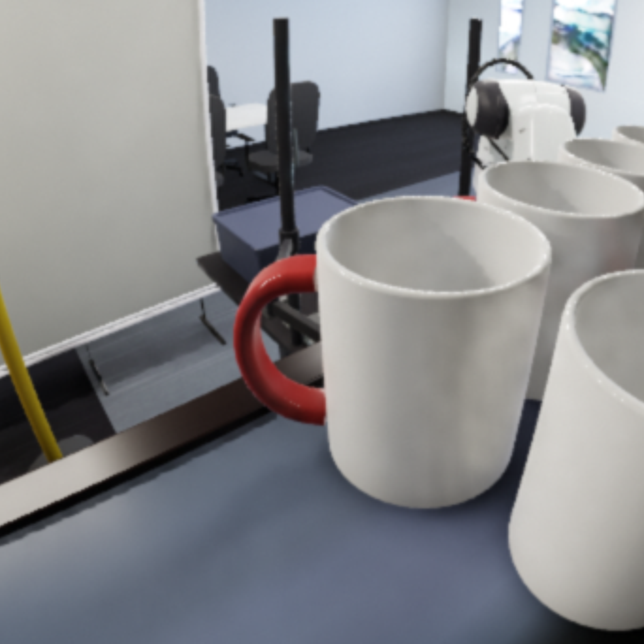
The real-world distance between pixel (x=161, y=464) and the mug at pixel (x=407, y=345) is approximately 13.2 centimetres.
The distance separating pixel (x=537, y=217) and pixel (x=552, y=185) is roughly 7.7 centimetres.
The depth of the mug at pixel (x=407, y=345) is 15.6 centimetres.
